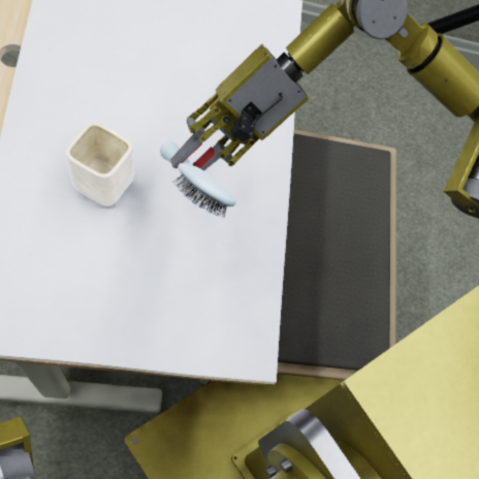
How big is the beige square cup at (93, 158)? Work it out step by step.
Real size ≈ 12.0 cm
Edges: (70, 143), (130, 183)
Size in the image = √((130 - 70)² + (183 - 143)²) = 72 px
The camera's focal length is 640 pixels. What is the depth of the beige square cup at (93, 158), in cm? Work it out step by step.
Distance = focal length × real size / size in the image = 640 × 12.0 / 72 = 106.7 cm
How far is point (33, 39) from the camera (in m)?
1.136
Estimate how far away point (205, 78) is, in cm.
120.2
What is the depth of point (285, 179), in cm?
117.8
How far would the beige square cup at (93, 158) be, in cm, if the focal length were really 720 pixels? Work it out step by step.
Distance = focal length × real size / size in the image = 720 × 12.0 / 72 = 120.0 cm
